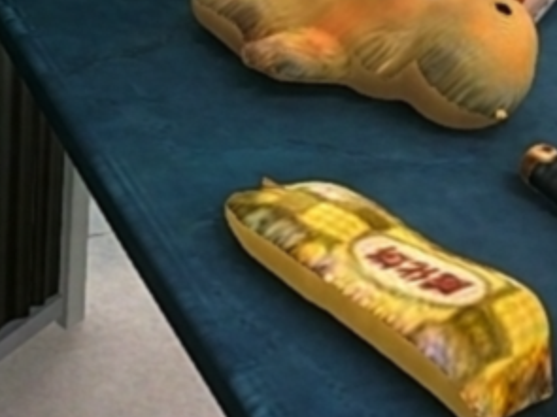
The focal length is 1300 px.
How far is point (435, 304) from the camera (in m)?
0.650
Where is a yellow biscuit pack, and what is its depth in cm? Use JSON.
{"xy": [461, 310], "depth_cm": 64.7}
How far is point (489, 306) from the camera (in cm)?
65.1
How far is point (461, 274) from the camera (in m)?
0.672
